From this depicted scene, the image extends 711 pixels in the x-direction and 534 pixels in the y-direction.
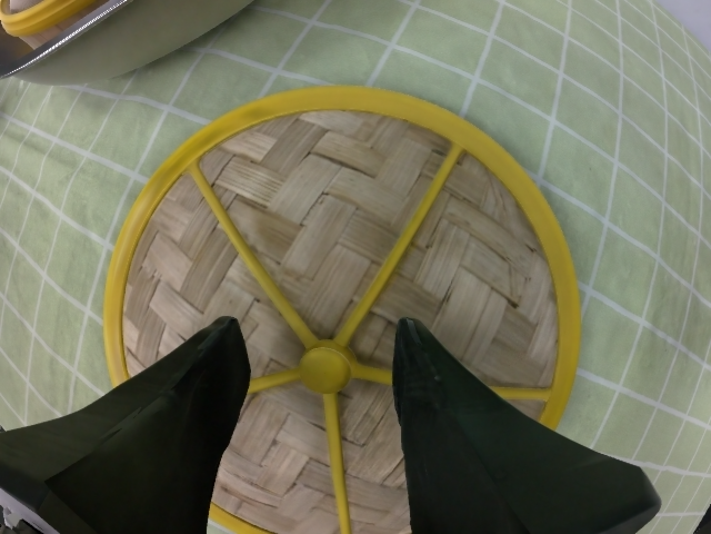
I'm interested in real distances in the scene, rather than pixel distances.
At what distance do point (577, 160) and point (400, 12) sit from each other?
0.421 ft

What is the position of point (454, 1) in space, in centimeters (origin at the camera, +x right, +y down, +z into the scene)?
(6.1, -16.2, 15.2)

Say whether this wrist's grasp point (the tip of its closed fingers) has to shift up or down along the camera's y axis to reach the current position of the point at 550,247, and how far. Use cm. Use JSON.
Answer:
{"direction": "up", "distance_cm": 3.0}

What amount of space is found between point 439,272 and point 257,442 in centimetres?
8.9

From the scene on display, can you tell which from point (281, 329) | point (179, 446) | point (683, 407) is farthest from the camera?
point (683, 407)

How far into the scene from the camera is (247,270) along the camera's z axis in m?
0.111

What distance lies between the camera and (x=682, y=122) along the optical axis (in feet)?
0.482

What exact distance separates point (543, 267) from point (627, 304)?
75mm

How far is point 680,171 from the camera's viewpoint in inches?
5.67

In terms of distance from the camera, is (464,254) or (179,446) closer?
(179,446)

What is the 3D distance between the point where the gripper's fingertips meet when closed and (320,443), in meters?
0.043

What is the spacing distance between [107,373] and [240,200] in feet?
0.409

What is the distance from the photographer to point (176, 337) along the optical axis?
112mm

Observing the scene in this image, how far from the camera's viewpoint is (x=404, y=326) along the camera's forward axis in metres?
0.074

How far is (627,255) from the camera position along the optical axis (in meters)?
0.141

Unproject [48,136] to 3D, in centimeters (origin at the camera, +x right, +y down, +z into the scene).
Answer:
(-21.5, -9.1, 14.9)

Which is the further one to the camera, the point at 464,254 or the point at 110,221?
the point at 110,221

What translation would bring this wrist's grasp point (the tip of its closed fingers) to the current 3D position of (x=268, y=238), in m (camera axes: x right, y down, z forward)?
(-0.021, -0.031, 0.023)

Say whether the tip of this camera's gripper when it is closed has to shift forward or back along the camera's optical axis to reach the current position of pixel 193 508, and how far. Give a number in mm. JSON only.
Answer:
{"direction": "back", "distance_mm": 35}

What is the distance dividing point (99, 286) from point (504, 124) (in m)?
0.228

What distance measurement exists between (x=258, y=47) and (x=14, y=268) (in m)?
0.218

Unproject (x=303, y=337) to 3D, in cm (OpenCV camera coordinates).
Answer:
(-1.6, 2.2, 10.1)

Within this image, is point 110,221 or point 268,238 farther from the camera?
point 110,221

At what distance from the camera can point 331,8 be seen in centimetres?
15.2

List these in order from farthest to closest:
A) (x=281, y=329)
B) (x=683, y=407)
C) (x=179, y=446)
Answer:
(x=683, y=407) > (x=281, y=329) > (x=179, y=446)

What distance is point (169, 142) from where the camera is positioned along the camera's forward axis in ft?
0.477

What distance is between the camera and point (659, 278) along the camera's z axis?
13.9 cm
